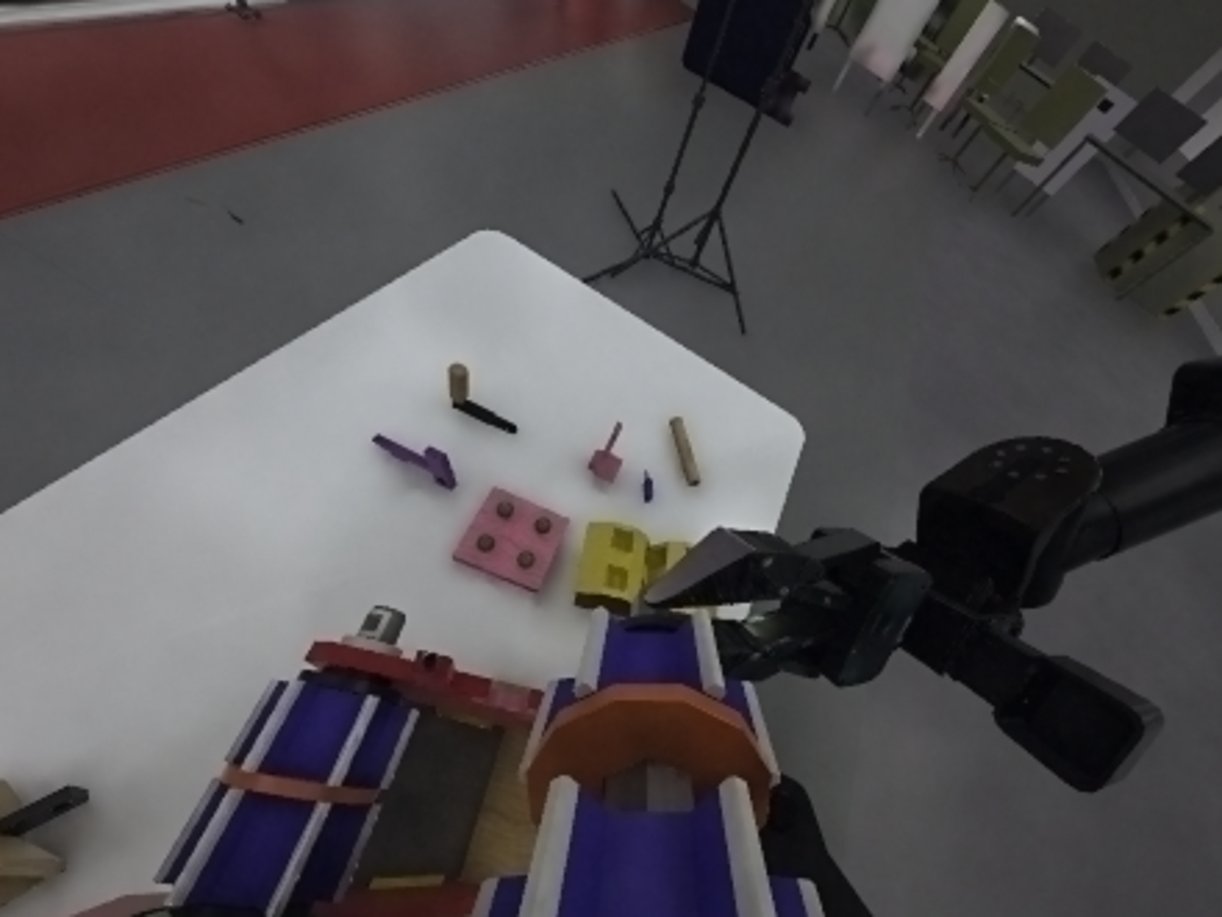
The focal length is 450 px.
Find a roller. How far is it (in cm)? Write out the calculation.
Position in the image: (281, 773)
Edge pixels: (225, 768), (363, 850)
Apparent span = √((363 − 225)² + (850 − 768)²) = 161 px
Physical span ≈ 7.0 cm
Distance from the camera = focal length × physical span / apparent span = 450 × 7.0 / 161 = 19.6 cm
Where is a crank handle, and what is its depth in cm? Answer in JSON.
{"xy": [462, 376], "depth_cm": 47.6}
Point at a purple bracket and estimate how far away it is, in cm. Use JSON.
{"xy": [440, 459], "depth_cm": 42.7}
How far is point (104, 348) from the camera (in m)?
1.176
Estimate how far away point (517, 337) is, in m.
0.607
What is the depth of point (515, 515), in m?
0.472
